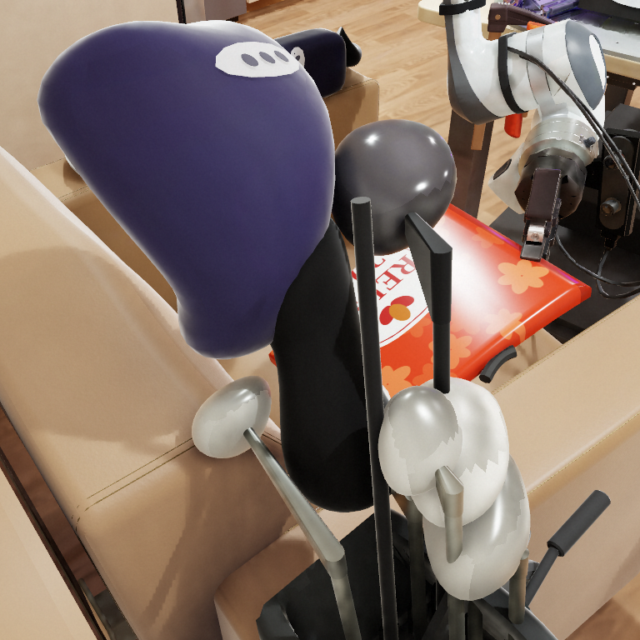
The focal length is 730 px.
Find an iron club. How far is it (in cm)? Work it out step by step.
Pixel: (409, 457)
Endpoints: (384, 476), (454, 473)
Apparent span = √((454 - 384)² + (476 - 473)²) = 70 px
True span ≈ 3.7 cm
Depth = focal length · true span / apparent span = 730 · 3.7 / 70 = 38.6 cm
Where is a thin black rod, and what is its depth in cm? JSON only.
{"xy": [386, 588], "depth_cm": 45.6}
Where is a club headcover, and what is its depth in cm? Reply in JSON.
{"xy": [126, 97], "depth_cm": 35.8}
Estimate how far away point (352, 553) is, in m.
0.499
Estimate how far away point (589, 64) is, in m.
0.862
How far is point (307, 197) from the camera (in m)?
0.379
